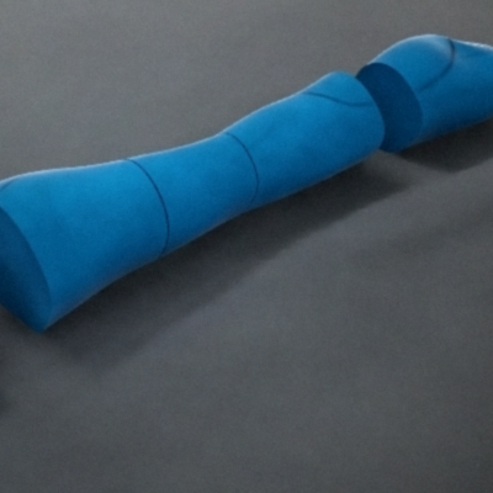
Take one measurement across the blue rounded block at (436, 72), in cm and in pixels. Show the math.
Actual size ~ 2.8 cm
Edge pixels: (424, 35), (457, 130)
Apparent size = sqrt((457 - 424)**2 + (130 - 35)**2) = 101 px
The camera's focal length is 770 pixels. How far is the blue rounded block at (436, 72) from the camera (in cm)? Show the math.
Distance = focal length * actual size / apparent size = 770 * 2.8 / 101 = 21.3 cm
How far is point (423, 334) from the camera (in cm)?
15.8
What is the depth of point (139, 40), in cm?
29.5
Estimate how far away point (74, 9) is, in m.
0.326
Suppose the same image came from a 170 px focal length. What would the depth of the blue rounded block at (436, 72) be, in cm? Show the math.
Distance = focal length * actual size / apparent size = 170 * 2.8 / 101 = 4.7 cm
